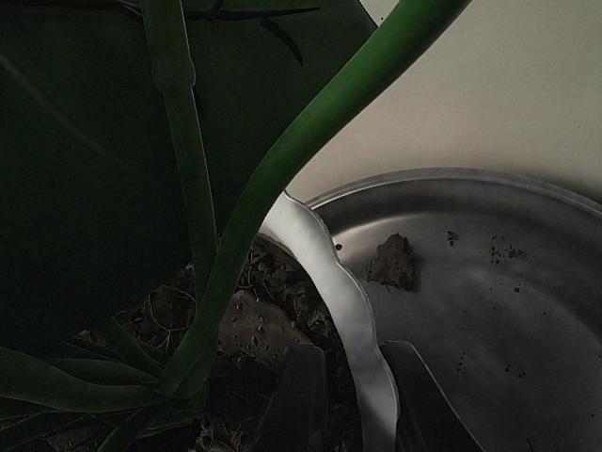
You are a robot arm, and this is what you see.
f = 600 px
Input: what depth is the white pot located at (x=319, y=259) at
Answer in cm. Just the number.
Output: 9.5
Input: what depth is point (x=272, y=356) at
Answer in cm. Just the number.
Output: 12.3
Input: what depth is point (x=231, y=416) at
Answer in cm. Just the number.
Output: 12.8
Input: what depth is point (x=413, y=170) at
Answer in cm. Just the number.
Output: 20.6
Input: what depth is point (x=198, y=5) at
Answer in cm. Just the number.
Output: 8.6
Input: what depth is point (x=313, y=276) at
Answer in cm. Just the number.
Output: 9.8
Input: I want to know how far point (x=14, y=183) is from the camera. Answer in cm. Just the number.
Output: 6.5
Input: What depth would a depth sensor at the camera report for point (x=589, y=101)? Answer in cm. Just the number.
Output: 20.5
